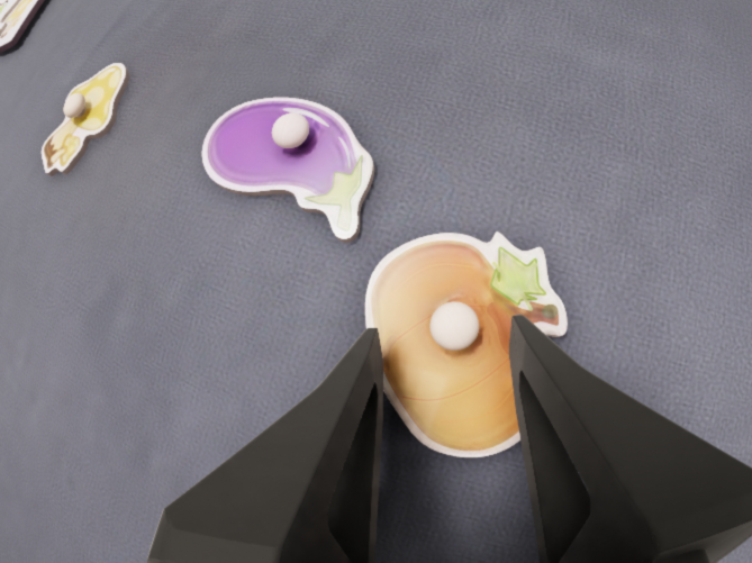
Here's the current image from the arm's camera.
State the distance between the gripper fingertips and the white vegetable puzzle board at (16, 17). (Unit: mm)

About 414 millimeters

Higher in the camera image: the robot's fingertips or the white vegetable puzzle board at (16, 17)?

The white vegetable puzzle board at (16, 17)

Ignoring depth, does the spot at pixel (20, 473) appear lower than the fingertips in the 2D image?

Yes

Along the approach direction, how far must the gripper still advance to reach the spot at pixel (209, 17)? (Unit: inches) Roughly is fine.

About 5 inches

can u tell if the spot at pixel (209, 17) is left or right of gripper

Left

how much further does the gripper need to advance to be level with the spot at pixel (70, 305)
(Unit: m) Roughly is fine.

About 0.02 meters

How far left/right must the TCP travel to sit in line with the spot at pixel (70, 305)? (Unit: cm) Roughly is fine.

Left 15 centimeters

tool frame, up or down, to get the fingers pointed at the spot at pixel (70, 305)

Down

